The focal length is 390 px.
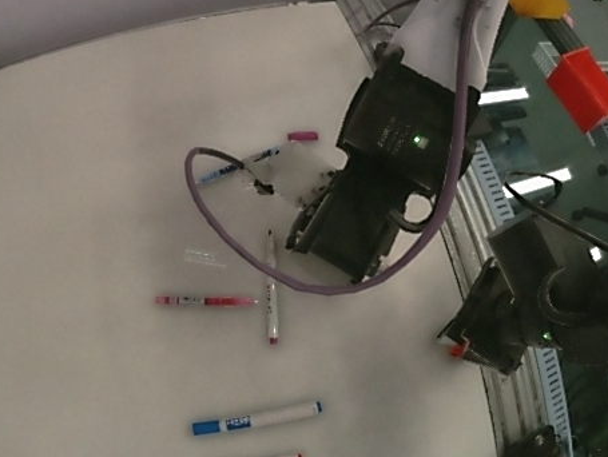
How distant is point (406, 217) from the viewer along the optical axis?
0.514 metres

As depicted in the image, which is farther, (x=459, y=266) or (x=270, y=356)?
(x=459, y=266)

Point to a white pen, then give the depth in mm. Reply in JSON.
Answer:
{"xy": [249, 421], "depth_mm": 396}

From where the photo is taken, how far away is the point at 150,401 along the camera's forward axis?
0.402 m

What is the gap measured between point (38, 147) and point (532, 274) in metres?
0.635

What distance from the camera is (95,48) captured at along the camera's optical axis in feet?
1.831

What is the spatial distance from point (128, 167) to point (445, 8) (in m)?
0.444

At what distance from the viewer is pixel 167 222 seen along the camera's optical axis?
18.69 inches

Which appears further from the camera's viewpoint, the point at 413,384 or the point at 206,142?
the point at 206,142

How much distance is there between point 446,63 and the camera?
0.204 metres

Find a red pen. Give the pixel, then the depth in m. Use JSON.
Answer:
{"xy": [167, 299], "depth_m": 0.434}

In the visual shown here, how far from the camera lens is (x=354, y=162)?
0.896 ft

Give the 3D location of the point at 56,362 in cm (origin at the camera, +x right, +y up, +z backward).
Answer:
(-29.5, -17.5, -39.7)

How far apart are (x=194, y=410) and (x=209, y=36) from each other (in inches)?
22.09

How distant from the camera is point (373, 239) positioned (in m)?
0.258

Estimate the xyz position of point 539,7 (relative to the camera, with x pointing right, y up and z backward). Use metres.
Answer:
(0.551, 0.463, -0.678)

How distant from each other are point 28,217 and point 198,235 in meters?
0.251

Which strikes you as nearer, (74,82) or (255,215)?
(255,215)

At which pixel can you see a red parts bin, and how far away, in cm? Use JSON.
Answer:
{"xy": [588, 91], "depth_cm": 55.1}

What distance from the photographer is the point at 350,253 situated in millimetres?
254
